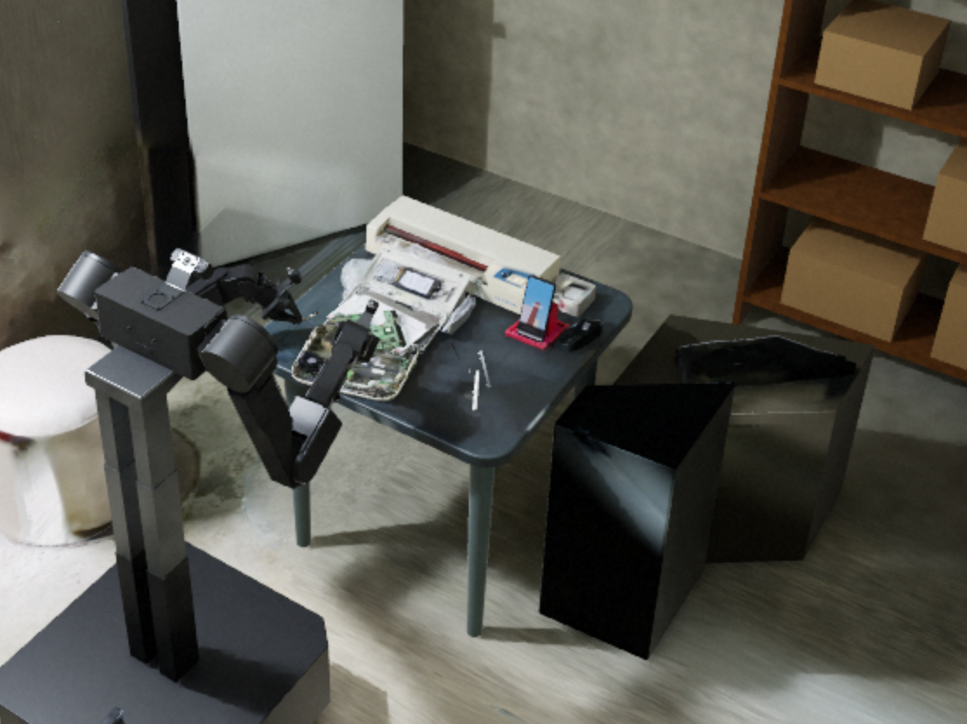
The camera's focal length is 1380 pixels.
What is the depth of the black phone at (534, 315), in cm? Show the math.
Real size ≈ 16.5 cm
Edges: (529, 338), (543, 278)
Size in pixels = √((543 - 529)² + (338 - 278)²) = 62 px
Depth = focal length × real size / size in pixels = 1380 × 16.5 / 62 = 367.3 cm
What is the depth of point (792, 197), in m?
4.489
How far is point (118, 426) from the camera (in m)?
2.889
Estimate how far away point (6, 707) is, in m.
3.153
